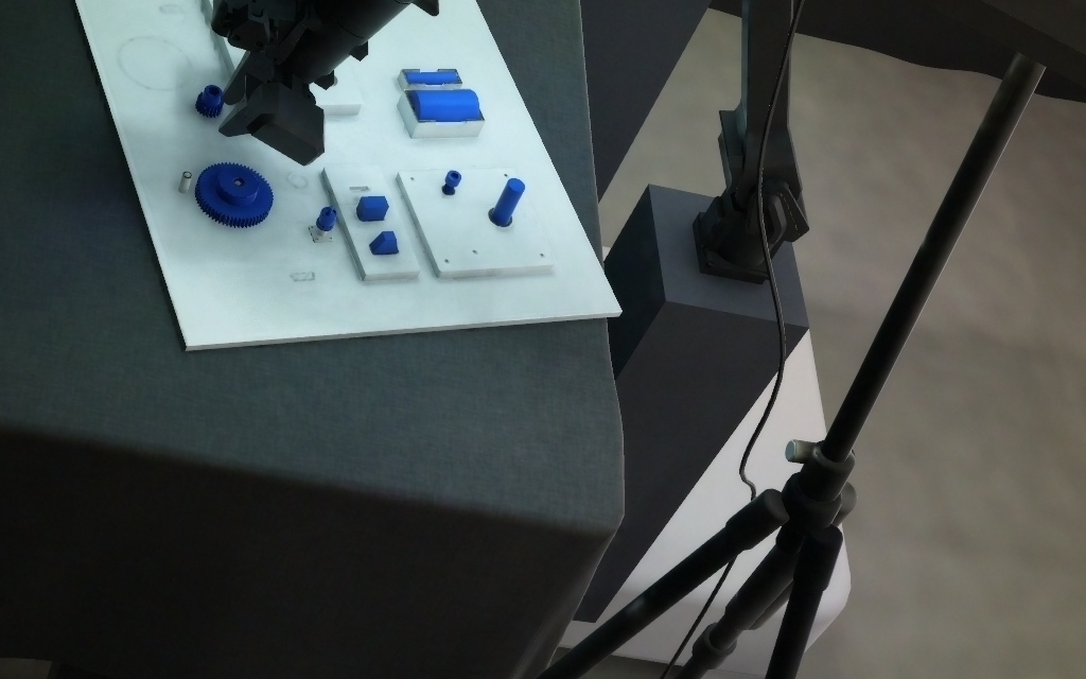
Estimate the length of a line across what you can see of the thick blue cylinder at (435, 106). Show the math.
Real span: about 5.9 cm
Edges: (412, 106), (479, 106)
Span in the image = 479 - 412 = 67 px
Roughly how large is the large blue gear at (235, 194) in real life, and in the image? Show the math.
Real span: about 6.2 cm
Edges: (196, 184), (271, 205)
Span in the image = sqrt((271 - 196)^2 + (205 - 184)^2) = 78 px
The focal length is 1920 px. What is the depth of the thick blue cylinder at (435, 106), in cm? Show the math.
Distance from the camera = focal length * real span / span in the image = 1920 * 5.9 / 67 = 169.1 cm
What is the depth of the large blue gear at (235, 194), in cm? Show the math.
Distance from the camera = focal length * real span / span in the image = 1920 * 6.2 / 78 = 152.6 cm
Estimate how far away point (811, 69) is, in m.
3.233
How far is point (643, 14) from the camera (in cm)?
207.0
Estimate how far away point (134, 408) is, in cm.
139.0
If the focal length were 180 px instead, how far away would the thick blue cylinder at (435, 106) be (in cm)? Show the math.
Distance from the camera = focal length * real span / span in the image = 180 * 5.9 / 67 = 15.9 cm
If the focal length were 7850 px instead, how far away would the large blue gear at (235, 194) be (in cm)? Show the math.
Distance from the camera = focal length * real span / span in the image = 7850 * 6.2 / 78 = 624.0 cm
